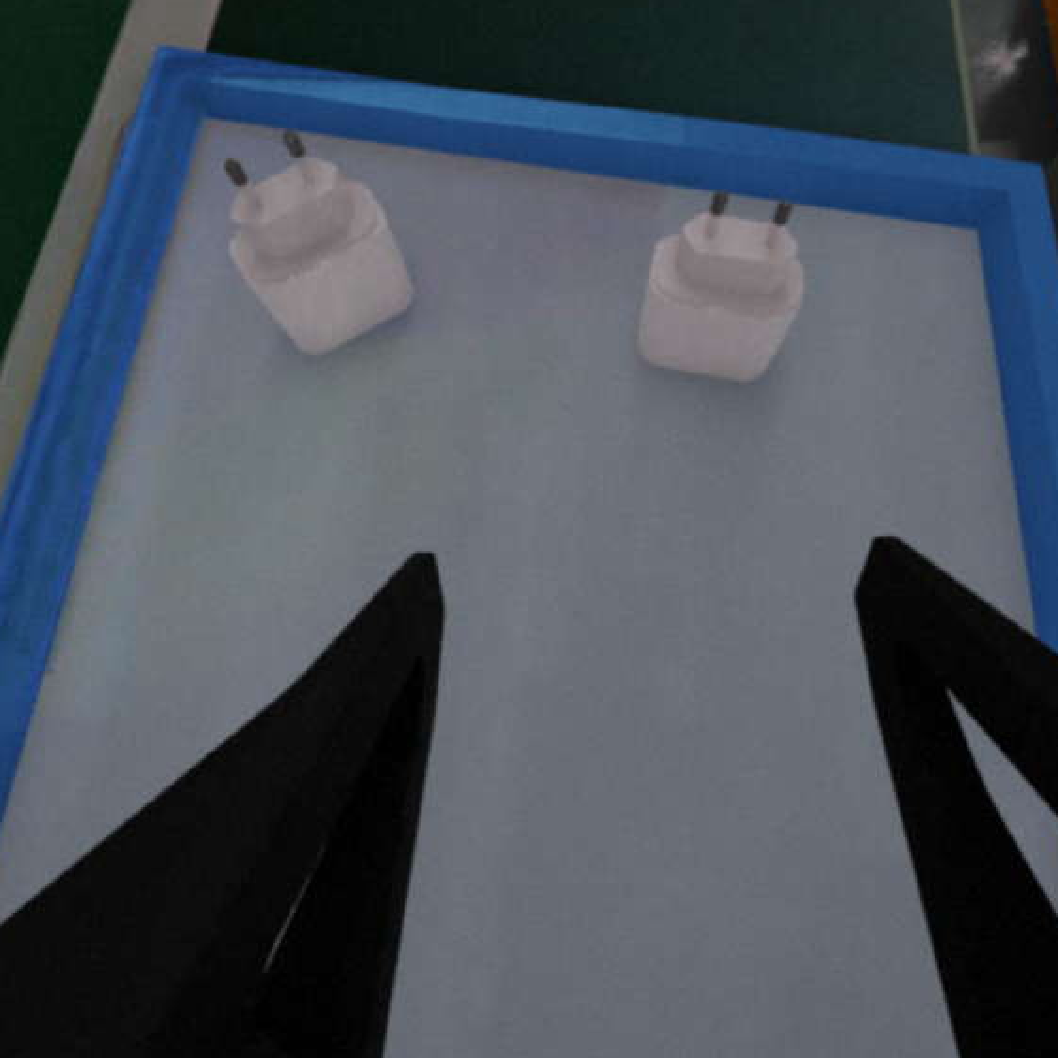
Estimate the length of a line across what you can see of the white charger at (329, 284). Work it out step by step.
Actual span ≈ 4.7 cm
Opposite edges: (273, 314), (397, 250)
Span in pixels = √((397 - 273)² + (314 - 250)²) = 140 px
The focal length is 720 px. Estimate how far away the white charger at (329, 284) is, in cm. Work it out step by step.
Distance = focal length × actual span / span in pixels = 720 × 4.7 / 140 = 24.2 cm
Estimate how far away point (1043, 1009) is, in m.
0.081
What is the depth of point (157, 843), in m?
0.056
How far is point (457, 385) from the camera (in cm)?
26.5
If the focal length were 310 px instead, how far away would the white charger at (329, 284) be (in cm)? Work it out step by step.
Distance = focal length × actual span / span in pixels = 310 × 4.7 / 140 = 10.4 cm
